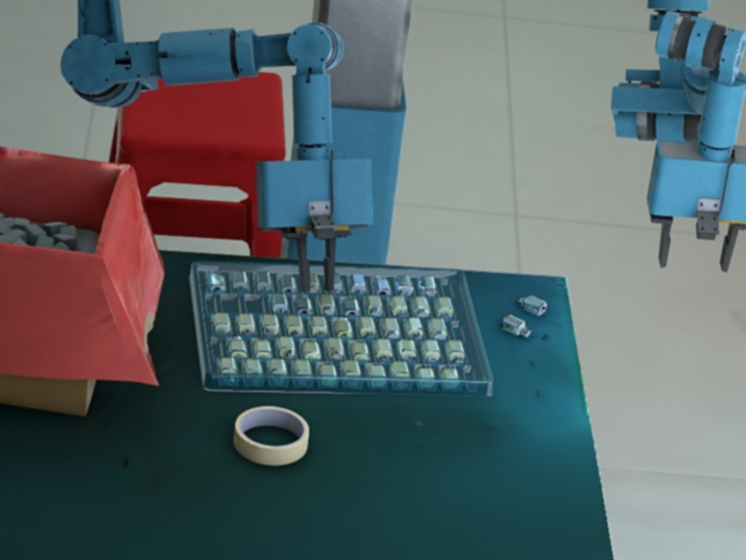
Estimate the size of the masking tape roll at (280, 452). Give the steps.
Physical span ≈ 8.8 cm
Opposite edges: (234, 431), (307, 439)
Apparent span = sqrt((307 - 234)^2 + (439 - 431)^2) = 73 px
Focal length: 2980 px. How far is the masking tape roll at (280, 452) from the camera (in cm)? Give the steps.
Distance = focal length * physical span / apparent span = 2980 * 8.8 / 73 = 359.2 cm
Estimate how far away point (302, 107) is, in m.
3.74
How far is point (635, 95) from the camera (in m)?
3.89
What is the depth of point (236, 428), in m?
3.54
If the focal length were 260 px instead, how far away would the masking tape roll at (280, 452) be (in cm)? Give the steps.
Distance = focal length * physical span / apparent span = 260 * 8.8 / 73 = 31.3 cm
